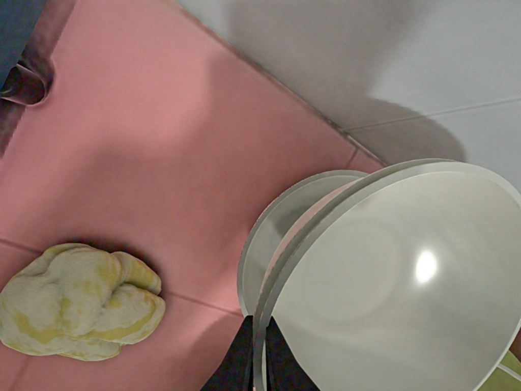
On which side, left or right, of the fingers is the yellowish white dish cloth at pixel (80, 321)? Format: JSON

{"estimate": "left"}

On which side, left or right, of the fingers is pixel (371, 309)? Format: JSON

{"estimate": "right"}

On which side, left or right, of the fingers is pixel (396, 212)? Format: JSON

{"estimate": "right"}

